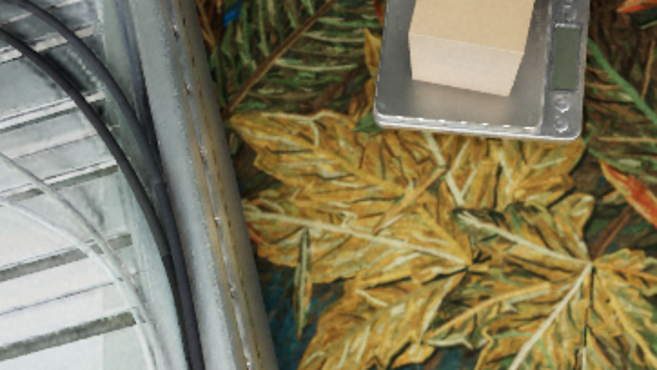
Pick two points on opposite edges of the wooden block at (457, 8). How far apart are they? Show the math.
Actual size ≈ 5.9 cm
Edge pixels: (415, 0), (529, 22)
Size in pixels = √((529 − 415)² + (22 − 0)²) = 116 px
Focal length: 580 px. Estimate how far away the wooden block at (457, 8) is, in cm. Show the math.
Distance from the camera = focal length × actual size ÷ size in pixels = 580 × 5.9 ÷ 116 = 29.5 cm
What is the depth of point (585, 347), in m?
0.336
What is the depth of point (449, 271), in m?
0.351
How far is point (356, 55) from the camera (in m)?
0.379
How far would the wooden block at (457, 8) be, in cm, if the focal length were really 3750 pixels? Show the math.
Distance from the camera = focal length × actual size ÷ size in pixels = 3750 × 5.9 ÷ 116 = 190.7 cm
